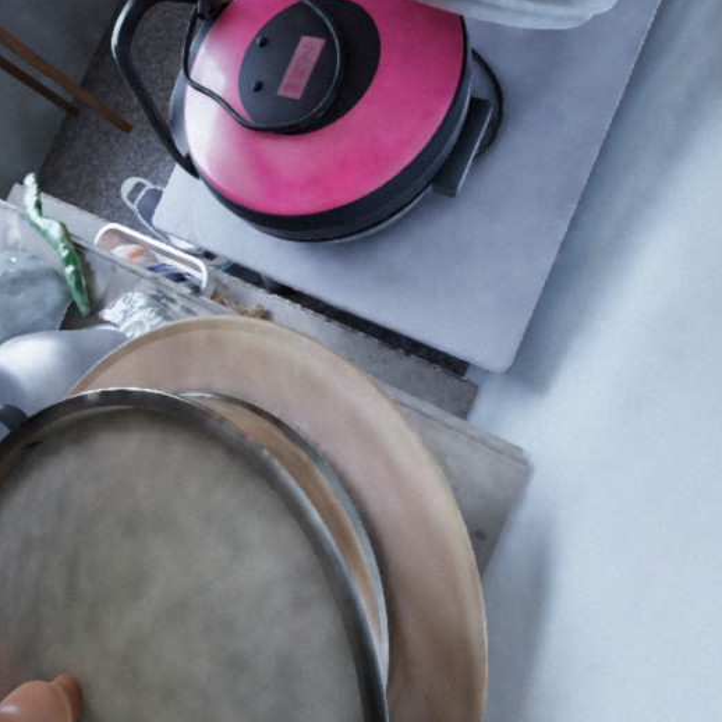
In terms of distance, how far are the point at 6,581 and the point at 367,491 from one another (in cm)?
23.4

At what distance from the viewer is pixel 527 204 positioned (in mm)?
329

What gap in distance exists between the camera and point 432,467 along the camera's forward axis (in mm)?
232

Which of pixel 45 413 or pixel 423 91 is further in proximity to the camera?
pixel 423 91

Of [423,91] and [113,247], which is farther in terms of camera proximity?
[113,247]

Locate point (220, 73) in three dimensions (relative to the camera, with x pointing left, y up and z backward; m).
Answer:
(0.150, 0.315, -0.281)

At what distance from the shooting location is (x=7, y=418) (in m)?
0.221

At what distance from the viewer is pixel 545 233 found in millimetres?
327

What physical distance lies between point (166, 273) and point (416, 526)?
2.575 ft

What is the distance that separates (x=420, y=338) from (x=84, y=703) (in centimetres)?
34.5

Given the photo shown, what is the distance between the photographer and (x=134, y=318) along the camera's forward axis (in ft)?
1.293

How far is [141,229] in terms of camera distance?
1.442 m

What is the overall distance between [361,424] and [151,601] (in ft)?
0.496

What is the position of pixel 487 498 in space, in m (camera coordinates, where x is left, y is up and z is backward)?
(-0.124, -0.124, -0.340)

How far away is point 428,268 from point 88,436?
34.0 cm

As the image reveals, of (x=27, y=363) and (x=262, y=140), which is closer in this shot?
(x=262, y=140)

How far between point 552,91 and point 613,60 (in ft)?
0.224

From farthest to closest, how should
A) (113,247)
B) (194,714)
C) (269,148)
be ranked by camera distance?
(113,247) > (269,148) > (194,714)

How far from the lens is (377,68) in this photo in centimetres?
24.3

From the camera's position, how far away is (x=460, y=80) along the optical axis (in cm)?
23.9

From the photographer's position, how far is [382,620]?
0.231 metres

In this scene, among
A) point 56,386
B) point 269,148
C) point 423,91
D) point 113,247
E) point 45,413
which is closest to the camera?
point 45,413

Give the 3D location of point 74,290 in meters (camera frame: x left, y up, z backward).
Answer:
(0.410, 0.111, -0.428)
